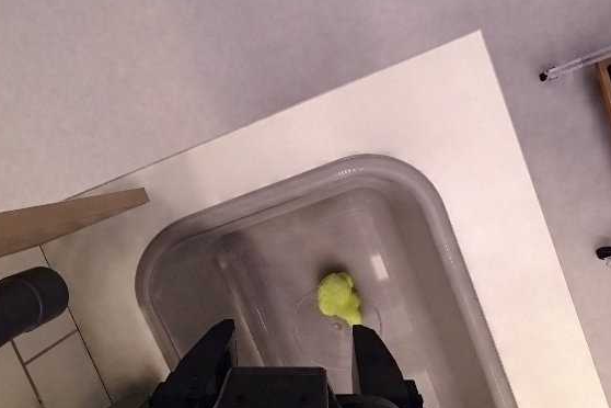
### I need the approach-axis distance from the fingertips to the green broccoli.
0.066 meters

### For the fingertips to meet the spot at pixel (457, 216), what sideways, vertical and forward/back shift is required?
0.086 meters to the right; 0.052 meters up; 0.032 meters forward

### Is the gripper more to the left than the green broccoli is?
yes

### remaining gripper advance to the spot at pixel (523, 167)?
0.032 meters

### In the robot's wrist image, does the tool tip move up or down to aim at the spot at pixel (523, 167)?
up

